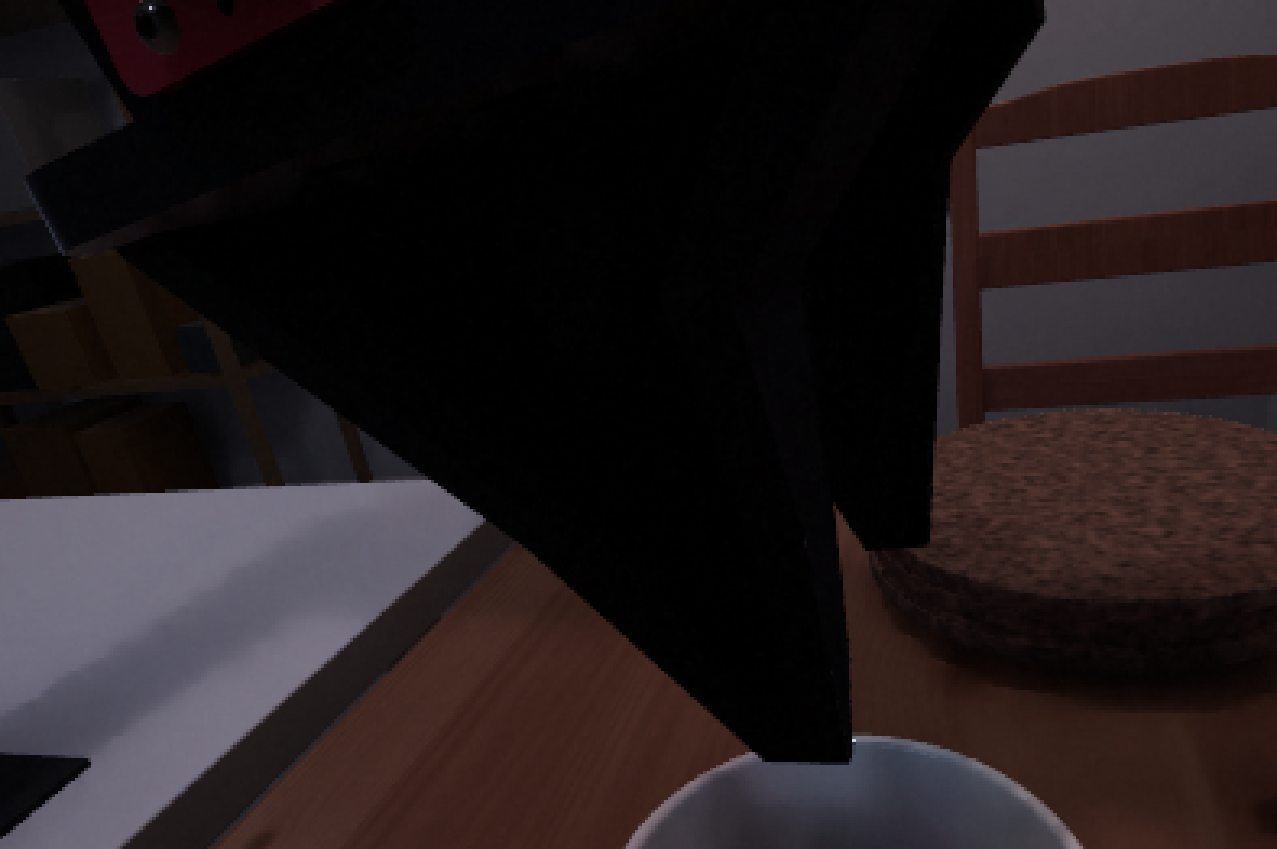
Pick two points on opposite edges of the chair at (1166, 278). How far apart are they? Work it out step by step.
True span ≈ 34.0 cm
Edges: (1165, 401), (1168, 65)
Apparent span = √((1168 - 1165)² + (401 - 65)²) = 336 px
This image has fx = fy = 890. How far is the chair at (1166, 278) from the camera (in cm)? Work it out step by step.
Distance = focal length × true span / apparent span = 890 × 34.0 / 336 = 90.1 cm
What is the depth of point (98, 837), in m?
0.284
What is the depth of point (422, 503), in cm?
51.0
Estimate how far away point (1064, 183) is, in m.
1.829
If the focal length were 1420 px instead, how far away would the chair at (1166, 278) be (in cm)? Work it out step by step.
Distance = focal length × true span / apparent span = 1420 × 34.0 / 336 = 143.7 cm
